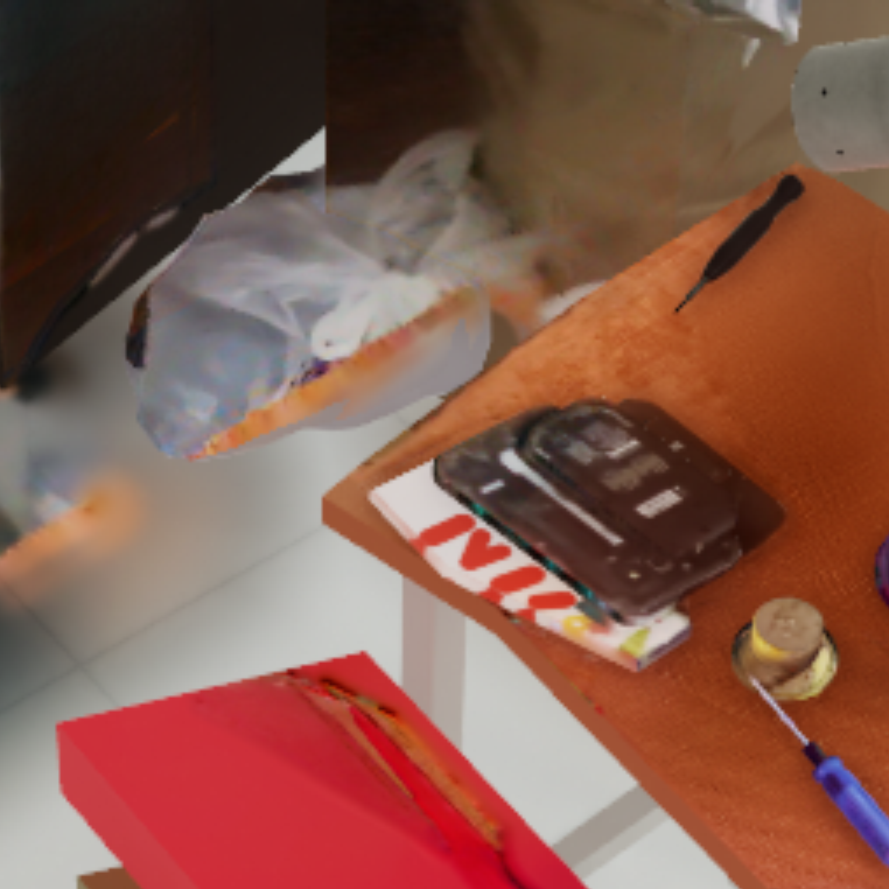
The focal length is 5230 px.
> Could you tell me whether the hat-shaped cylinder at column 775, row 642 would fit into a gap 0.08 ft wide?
no
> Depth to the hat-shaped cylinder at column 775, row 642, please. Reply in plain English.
In camera coordinates, the hat-shaped cylinder at column 775, row 642 has a depth of 8.5 ft.
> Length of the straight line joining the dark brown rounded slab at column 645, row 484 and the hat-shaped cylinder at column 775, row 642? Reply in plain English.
As the crow flies, the dark brown rounded slab at column 645, row 484 to the hat-shaped cylinder at column 775, row 642 is 0.4 ft.
